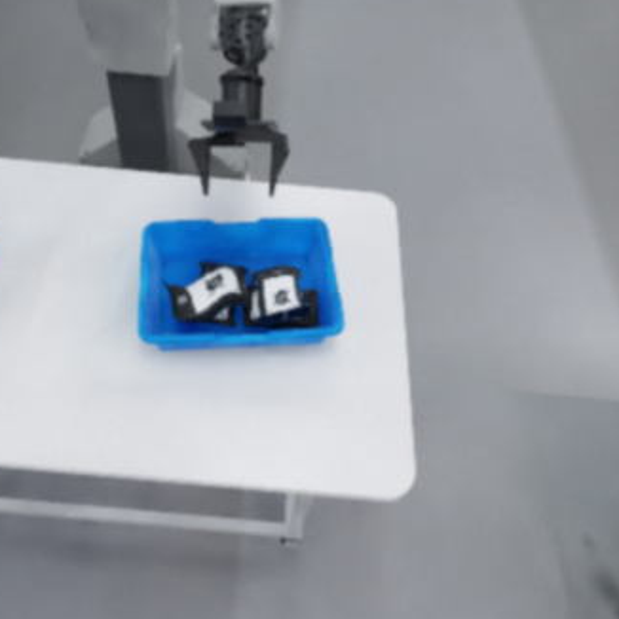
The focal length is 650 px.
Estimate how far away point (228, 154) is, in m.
1.88
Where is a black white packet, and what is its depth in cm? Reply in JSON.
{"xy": [221, 295], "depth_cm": 104.4}
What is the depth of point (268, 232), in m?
1.15
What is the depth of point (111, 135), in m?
1.84
